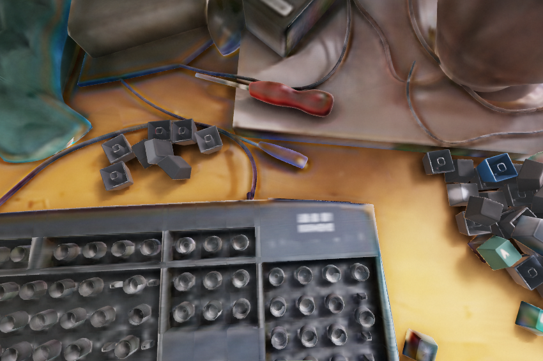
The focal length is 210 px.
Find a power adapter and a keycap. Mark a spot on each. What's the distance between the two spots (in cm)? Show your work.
Power adapter: pixel (273, 9), depth ≈ 14.9 cm
Keycap: pixel (481, 209), depth ≈ 14.3 cm
Difference across the image ≈ 20.4 cm
Depth difference = 14.9 - 14.3 = 0.6 cm
Distance = sqrt(difference across the image^2 + depth difference^2) = sqrt(20.4^2 + 0.6^2) = 20.4 cm
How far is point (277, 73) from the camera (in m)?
0.169
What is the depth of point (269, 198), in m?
0.151
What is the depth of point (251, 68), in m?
0.170
